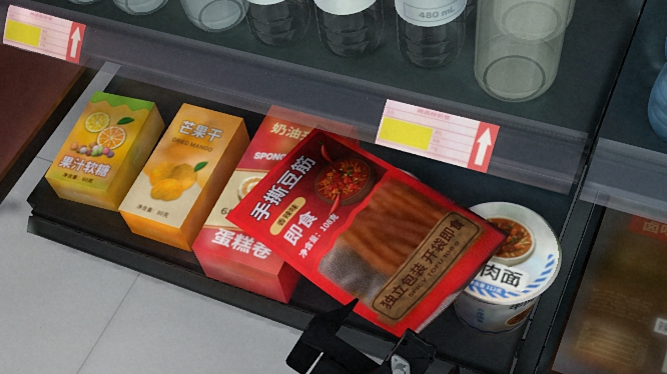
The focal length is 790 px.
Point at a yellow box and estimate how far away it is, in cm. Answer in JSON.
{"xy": [93, 165], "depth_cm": 105.0}
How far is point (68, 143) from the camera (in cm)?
107.7
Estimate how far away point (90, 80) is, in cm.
131.6
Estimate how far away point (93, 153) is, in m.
1.061
